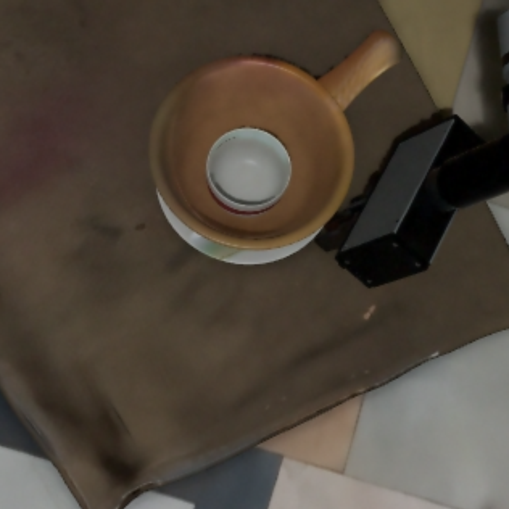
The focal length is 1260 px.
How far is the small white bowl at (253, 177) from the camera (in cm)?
116.2
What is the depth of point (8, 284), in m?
1.154
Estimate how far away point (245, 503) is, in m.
1.145
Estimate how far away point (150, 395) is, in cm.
114.3
